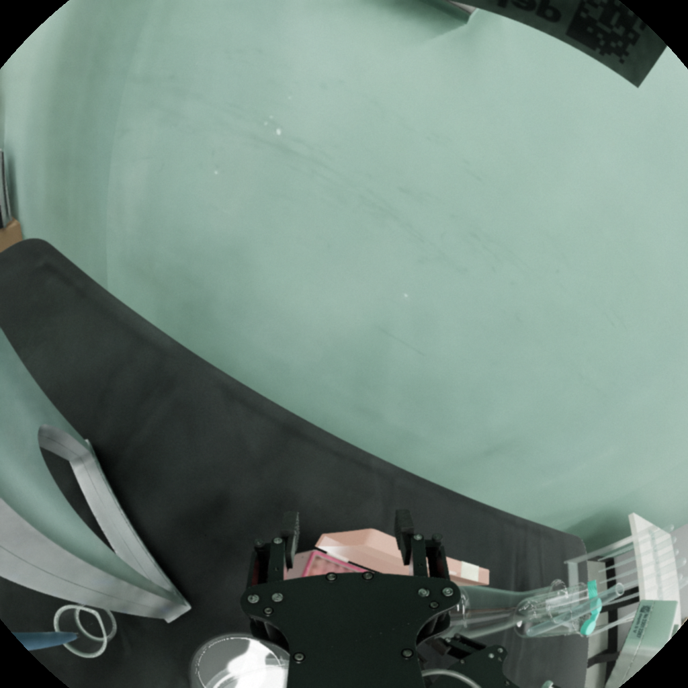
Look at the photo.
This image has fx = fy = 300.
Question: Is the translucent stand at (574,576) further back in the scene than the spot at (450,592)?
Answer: yes

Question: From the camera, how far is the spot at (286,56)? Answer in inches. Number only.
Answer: 11.4

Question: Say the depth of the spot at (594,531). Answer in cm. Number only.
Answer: 102.7

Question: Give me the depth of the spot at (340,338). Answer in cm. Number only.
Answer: 60.2

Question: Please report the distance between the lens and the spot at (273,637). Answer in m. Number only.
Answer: 0.081

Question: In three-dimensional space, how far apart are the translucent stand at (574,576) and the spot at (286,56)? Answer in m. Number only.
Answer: 0.981

